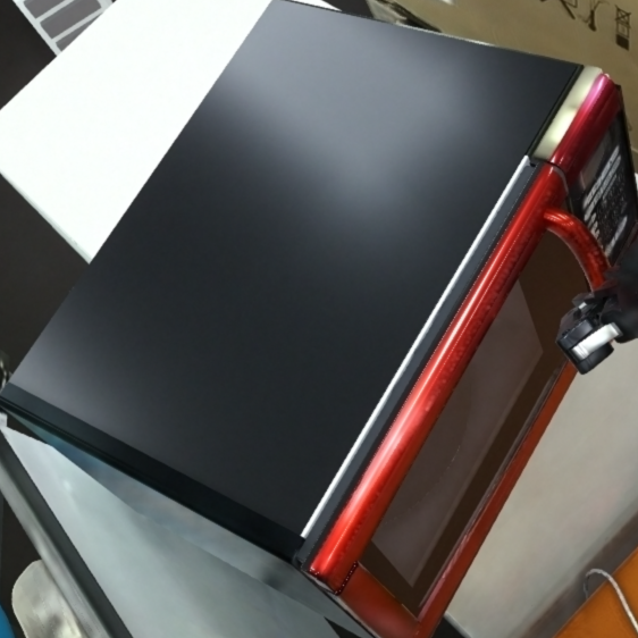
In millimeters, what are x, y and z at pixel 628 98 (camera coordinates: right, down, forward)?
(501, -357, 1872)

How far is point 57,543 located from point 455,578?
681mm

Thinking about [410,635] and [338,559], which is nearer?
[338,559]

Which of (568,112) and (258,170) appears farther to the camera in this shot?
(258,170)

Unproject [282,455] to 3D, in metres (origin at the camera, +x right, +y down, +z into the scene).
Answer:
(-0.028, 0.103, 0.858)

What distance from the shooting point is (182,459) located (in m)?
0.886

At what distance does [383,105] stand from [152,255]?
23.9cm

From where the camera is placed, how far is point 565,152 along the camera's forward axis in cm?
91.8

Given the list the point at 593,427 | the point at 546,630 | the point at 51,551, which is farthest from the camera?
the point at 546,630

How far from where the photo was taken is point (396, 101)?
3.263 feet

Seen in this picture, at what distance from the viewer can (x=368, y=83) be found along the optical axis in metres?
1.016

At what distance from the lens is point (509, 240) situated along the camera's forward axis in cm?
89.1

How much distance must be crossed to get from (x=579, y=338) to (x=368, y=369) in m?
0.219

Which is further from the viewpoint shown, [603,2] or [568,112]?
[603,2]

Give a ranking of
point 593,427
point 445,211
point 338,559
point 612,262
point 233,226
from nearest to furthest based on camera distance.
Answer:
1. point 338,559
2. point 445,211
3. point 233,226
4. point 612,262
5. point 593,427

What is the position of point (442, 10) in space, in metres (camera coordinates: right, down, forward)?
(0.231, -0.579, 2.175)

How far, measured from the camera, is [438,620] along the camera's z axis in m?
1.019

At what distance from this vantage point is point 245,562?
1009 mm

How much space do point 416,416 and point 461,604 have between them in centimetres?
61.8

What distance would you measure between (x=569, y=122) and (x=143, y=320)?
386mm

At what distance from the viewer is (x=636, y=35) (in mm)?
1742

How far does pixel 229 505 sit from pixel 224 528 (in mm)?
18

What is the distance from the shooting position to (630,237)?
3.608ft
